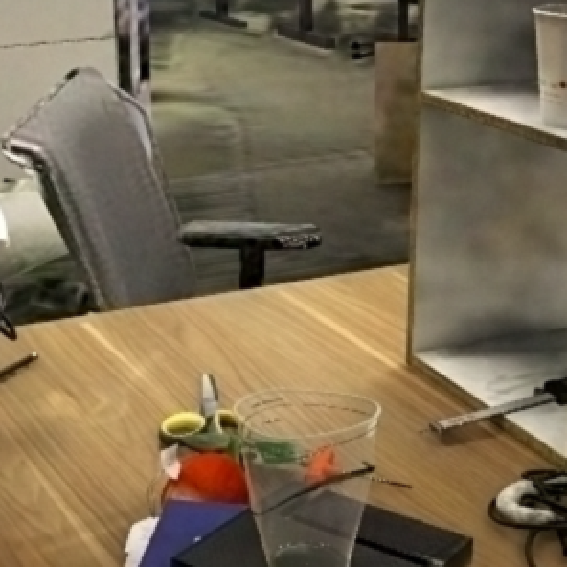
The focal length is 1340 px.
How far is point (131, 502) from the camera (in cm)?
120.5
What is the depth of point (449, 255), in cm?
149.1
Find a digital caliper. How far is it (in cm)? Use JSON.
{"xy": [550, 391], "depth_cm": 138.0}
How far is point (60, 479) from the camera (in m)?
1.248
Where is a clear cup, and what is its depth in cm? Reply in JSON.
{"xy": [288, 489], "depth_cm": 86.6}
